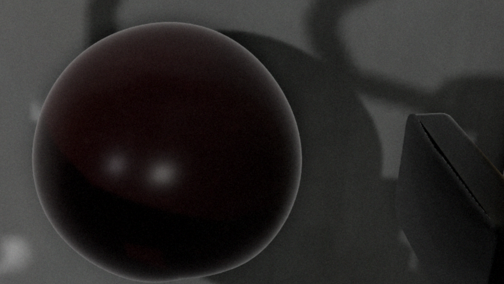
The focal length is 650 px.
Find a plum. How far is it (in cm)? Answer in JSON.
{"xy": [124, 189], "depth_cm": 11.3}
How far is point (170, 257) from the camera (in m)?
0.118
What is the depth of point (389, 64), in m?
0.158
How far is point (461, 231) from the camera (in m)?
0.091
